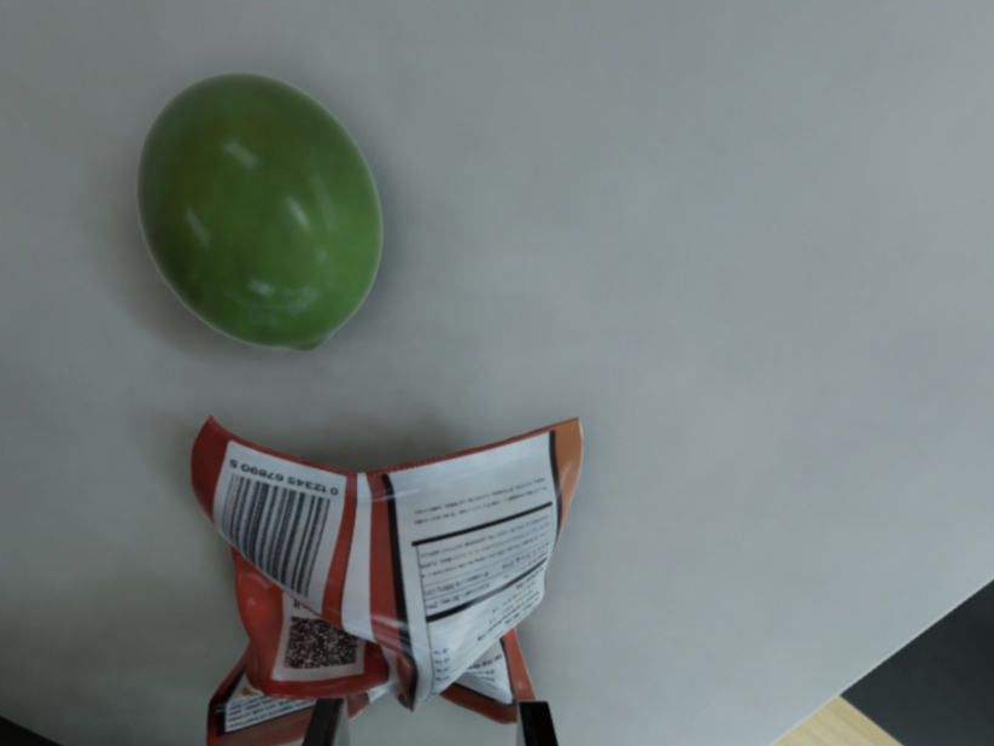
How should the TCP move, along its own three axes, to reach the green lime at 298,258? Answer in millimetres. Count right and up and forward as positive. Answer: (-28, +110, +15)
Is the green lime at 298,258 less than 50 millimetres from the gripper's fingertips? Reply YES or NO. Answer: NO.
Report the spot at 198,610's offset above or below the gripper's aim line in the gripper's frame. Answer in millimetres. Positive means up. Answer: -31
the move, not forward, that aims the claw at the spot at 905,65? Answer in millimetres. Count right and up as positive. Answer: (+145, +169)
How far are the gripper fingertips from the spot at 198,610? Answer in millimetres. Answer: 123
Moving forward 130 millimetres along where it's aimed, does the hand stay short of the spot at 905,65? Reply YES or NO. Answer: NO.
